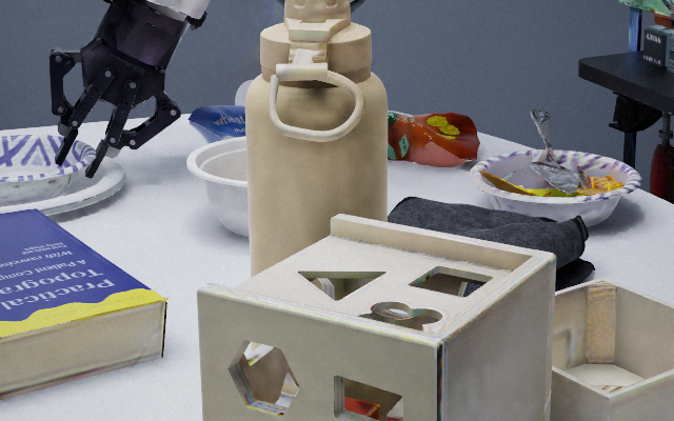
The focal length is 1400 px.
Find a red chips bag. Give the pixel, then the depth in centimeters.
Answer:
[439, 131], 144.4 centimeters

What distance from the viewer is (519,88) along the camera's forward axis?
2.959 meters

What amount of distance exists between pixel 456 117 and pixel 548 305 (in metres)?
0.720

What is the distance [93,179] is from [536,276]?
716 millimetres

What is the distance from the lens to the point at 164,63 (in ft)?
4.279

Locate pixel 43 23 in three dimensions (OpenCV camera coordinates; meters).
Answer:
(-0.541, -0.345, 2.586)

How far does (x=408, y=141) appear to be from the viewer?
1.410 meters

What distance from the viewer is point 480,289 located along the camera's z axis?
74.0 centimetres

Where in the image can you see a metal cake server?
[567,176]

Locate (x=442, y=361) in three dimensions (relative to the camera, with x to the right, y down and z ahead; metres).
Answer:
(0.049, 0.070, 0.652)

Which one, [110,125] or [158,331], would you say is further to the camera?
[110,125]

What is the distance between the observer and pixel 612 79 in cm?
136.4

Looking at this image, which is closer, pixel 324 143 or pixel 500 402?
pixel 500 402

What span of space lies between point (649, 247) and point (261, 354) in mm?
510

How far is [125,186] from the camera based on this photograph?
1.353m

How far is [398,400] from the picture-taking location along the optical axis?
83.1cm

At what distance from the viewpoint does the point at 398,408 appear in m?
0.797

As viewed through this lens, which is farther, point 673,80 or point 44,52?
point 44,52

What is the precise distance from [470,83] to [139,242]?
179.5cm
